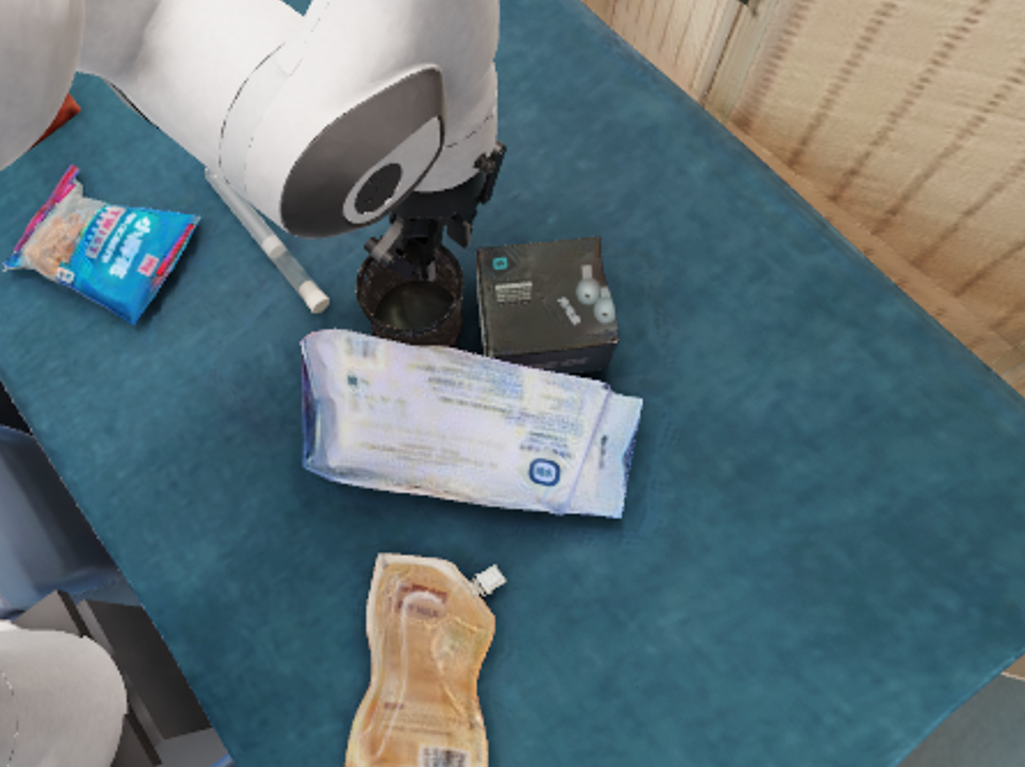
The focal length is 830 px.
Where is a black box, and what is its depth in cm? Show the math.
Position in the image: (542, 314)
Endpoints: (479, 315), (612, 302)
Span in the image = sqrt((612 - 479)^2 + (315 - 302)^2) = 134 px
Actual span ≈ 11.0 cm
Depth = focal length * actual span / span in the image = 830 * 11.0 / 134 = 68.1 cm
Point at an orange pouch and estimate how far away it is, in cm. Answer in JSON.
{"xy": [418, 703], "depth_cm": 65.2}
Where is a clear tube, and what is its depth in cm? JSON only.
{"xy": [233, 199], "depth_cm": 82.0}
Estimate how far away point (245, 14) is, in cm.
41.7
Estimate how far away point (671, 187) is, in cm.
79.5
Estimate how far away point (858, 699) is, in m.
0.641
